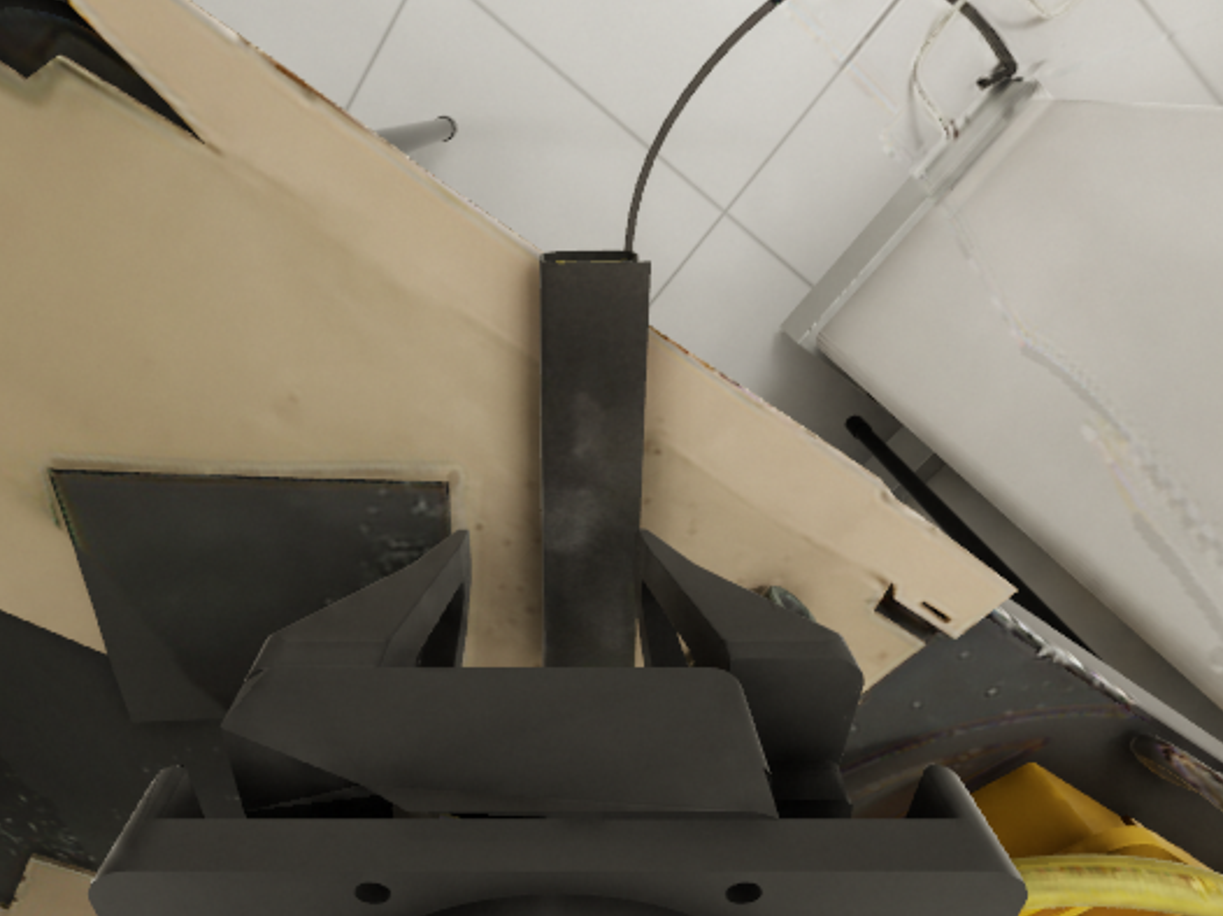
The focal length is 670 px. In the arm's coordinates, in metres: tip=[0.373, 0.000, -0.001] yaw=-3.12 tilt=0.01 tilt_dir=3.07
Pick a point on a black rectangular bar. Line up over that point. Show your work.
Black rectangular bar: at (594, 287)
Where the gripper would land: (551, 523)
Error right in the image ≈ 0.009 m
Error up in the image ≈ 0.066 m
Image right, in the arm's axes = (cos(yaw), sin(yaw)) = (cos(-3.12), sin(-3.12)) = (-1.000, -0.022)
Image up, in the arm's axes = (-sin(yaw), cos(yaw)) = (0.022, -1.000)
Move = error right · image right + error up · image up = 0.009 · (-1.000, -0.022) + 0.066 · (0.022, -1.000) = (-0.008, -0.066) m
Target = tip + move = (0.373, 0.000) + (-0.008, -0.066) = (0.365, -0.066) m
Distance to move = √((-0.008)² + (-0.066)²) = 0.066 m
Already lined up (within 0.02 m)? 0.066 ≥ 0.02, so no
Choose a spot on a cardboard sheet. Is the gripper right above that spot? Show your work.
Cardboard sheet: at (284, 240)
Where the gripper would land: (551, 523)
Error right in the image ≈ -0.065 m
Error up in the image ≈ 0.073 m
Image right, in the arm's axes = (cos(yaw), sin(yaw)) = (cos(-3.12), sin(-3.12)) = (-1.000, -0.022)
Image up, in the arm's axes = (-sin(yaw), cos(yaw)) = (0.022, -1.000)
Move = error right · image right + error up · image up = -0.065 · (-1.000, -0.022) + 0.073 · (0.022, -1.000) = (0.067, -0.072) m
Target = tip + move = (0.373, 0.000) + (0.067, -0.072) = (0.440, -0.072) m
Distance to move = √(0.067² + (-0.072)²) = 0.098 m
Lined up (within 0.02 m)? 0.098 ≥ 0.02, so no
